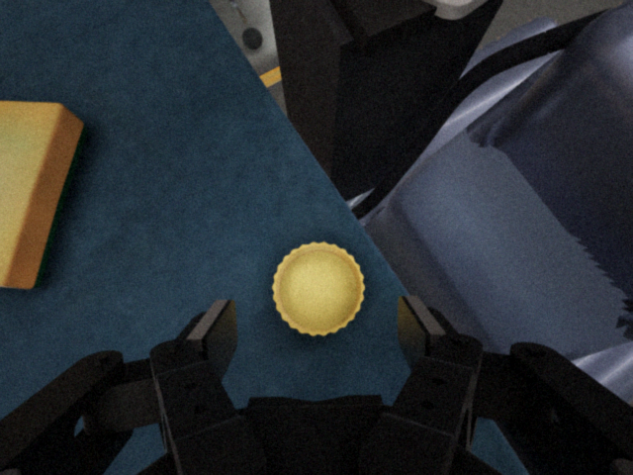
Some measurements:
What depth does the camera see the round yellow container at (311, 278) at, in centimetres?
19.6 cm
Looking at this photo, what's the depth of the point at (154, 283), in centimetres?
19.8 cm
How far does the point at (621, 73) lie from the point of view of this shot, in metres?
0.209 m
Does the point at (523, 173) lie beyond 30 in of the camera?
no
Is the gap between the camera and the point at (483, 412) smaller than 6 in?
yes
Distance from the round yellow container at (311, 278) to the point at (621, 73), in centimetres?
21.5 cm
